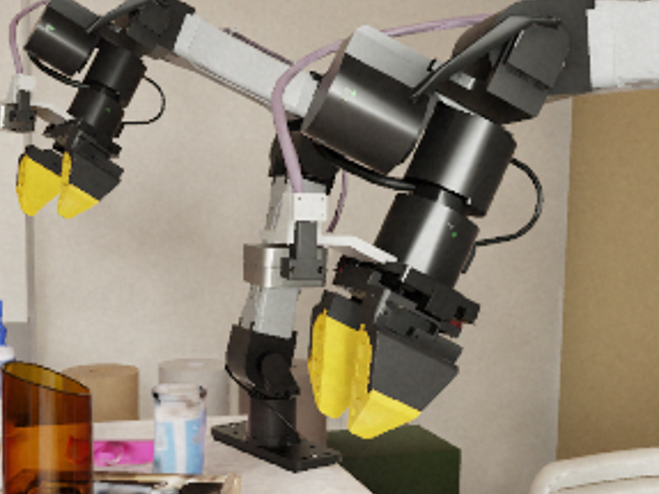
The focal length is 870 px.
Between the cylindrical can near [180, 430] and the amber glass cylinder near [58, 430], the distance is thirty centimetres.
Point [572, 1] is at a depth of fifty-three centimetres.
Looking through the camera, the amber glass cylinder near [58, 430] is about sixty-three centimetres away.
